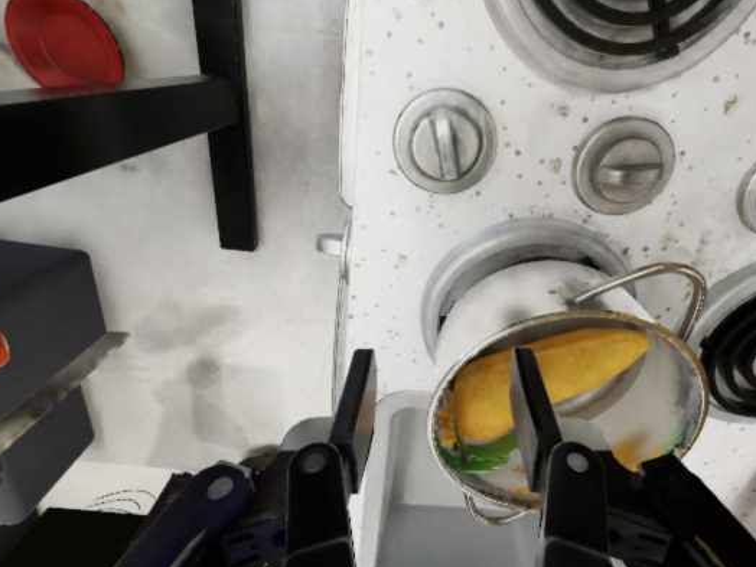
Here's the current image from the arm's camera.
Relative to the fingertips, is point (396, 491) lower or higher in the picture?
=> Lower.
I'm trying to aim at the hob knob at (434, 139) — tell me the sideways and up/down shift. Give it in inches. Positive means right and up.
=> -0.1, 2.5
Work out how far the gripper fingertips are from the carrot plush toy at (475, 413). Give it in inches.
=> 3.3
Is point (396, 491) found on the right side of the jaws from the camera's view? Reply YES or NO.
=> NO.
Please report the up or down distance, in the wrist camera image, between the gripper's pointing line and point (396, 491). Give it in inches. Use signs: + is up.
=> -12.7
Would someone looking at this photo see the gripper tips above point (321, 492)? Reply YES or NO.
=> YES.
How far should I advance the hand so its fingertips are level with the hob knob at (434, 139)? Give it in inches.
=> 3.6
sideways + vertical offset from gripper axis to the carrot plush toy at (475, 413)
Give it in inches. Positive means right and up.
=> 0.7, -2.7
